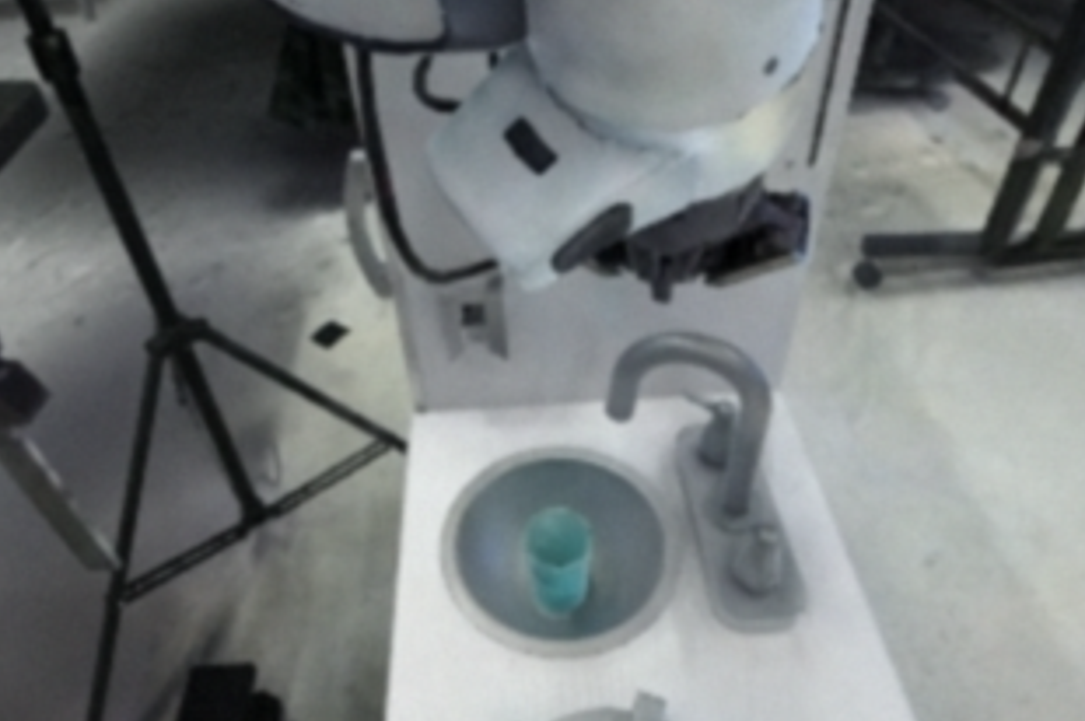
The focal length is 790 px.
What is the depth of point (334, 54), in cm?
190.7
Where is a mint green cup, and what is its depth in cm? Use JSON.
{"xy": [558, 575], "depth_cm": 52.9}
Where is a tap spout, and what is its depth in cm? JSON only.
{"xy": [743, 372], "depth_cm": 44.9}
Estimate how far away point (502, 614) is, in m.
0.553
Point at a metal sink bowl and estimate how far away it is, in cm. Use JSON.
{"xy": [484, 547], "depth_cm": 58.4}
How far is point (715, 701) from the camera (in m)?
0.457
